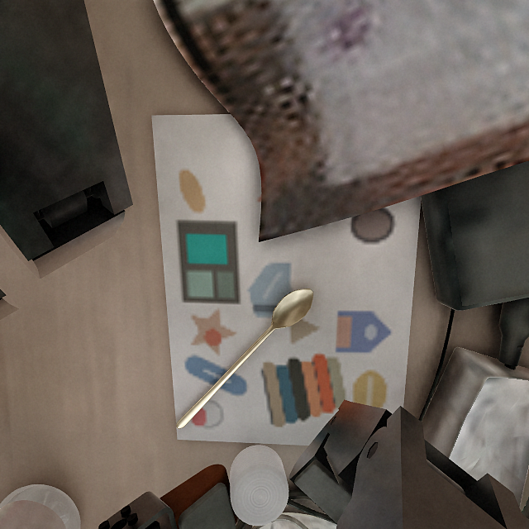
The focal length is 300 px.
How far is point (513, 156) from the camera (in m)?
0.144
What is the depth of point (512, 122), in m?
0.144
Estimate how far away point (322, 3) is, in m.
0.170
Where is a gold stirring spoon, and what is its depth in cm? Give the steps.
Position in the image: (281, 316)
Edge pixels: (176, 424), (310, 290)
Size in pixels = sqrt((310 - 176)^2 + (424 - 290)^2) = 190 px
Physical size ≈ 13.7 cm
Depth = focal length * physical size / size in pixels = 300 * 13.7 / 190 = 21.6 cm
